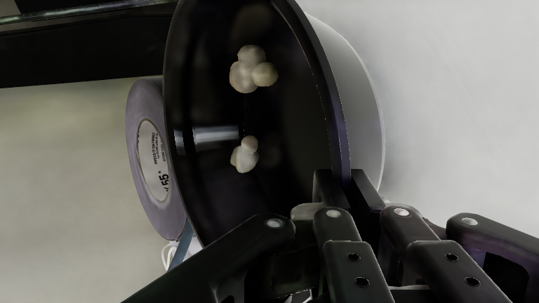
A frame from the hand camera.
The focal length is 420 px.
Taken left-right from the claw, the popcorn at (255, 64) is located 1.3 inches to the left.
On the wrist cam picture, the popcorn at (255, 64) is away from where the fingers aim, vertically, by 1.4 inches up.
Moving straight along its axis, the tool tip reaches the level of the popcorn at (255, 64) after 4.2 inches.
